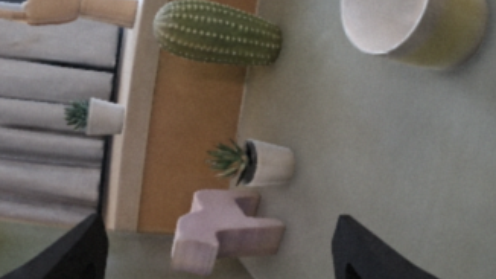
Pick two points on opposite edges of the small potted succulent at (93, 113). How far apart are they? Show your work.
Actual span ≈ 5.7 cm
Endpoints: (91, 133), (96, 99)
Span in pixels = √((96 - 91)² + (133 - 99)²) = 34 px
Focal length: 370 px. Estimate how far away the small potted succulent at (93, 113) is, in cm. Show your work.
Distance = focal length · actual span / span in pixels = 370 · 5.7 / 34 = 62.0 cm
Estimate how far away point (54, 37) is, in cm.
82.1
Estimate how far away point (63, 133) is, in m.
0.801
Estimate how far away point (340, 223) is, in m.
0.101
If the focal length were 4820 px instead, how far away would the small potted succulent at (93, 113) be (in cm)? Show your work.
Distance = focal length · actual span / span in pixels = 4820 · 5.7 / 34 = 808.1 cm
